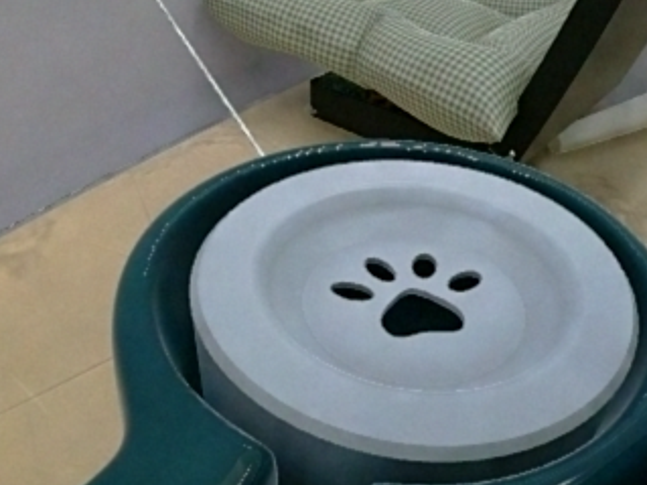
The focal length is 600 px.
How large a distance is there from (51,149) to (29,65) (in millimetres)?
79

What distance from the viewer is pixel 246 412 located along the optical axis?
93 millimetres

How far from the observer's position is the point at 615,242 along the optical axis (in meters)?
0.124

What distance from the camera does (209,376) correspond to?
4.03 inches

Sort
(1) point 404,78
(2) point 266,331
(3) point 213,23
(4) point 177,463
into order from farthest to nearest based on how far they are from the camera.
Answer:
(3) point 213,23, (1) point 404,78, (2) point 266,331, (4) point 177,463

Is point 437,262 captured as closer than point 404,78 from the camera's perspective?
Yes

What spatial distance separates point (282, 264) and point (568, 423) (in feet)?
0.216

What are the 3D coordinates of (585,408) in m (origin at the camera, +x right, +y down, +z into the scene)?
(0.041, 0.026, 0.087)

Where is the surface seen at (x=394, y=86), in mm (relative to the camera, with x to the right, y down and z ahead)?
(57, -121, 461)

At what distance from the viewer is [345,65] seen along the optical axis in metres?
0.500

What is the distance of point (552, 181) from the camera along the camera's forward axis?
0.466 ft

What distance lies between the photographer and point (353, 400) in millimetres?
88

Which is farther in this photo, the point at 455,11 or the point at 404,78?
the point at 455,11

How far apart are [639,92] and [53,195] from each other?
0.669m

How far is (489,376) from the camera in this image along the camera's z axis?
0.340 ft

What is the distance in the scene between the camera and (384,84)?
471 mm

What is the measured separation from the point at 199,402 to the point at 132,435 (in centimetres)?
1.1
